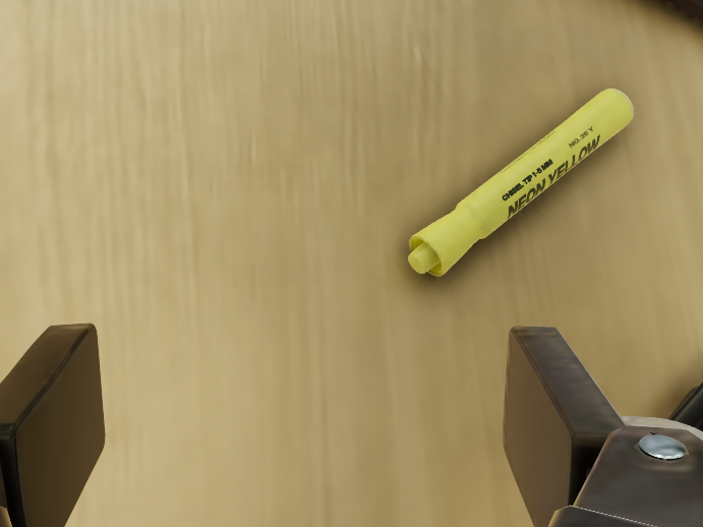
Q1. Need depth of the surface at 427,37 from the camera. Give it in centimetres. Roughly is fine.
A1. That's 37 centimetres.

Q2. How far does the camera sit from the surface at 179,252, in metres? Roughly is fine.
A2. 0.31 metres, roughly.

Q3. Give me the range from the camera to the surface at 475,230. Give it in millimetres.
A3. Roughly 325 millimetres from the viewpoint.

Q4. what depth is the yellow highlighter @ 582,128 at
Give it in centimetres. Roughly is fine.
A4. 35 centimetres.

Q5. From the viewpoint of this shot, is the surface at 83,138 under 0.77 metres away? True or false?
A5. true

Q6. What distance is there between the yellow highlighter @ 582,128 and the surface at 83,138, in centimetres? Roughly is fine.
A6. Approximately 20 centimetres.

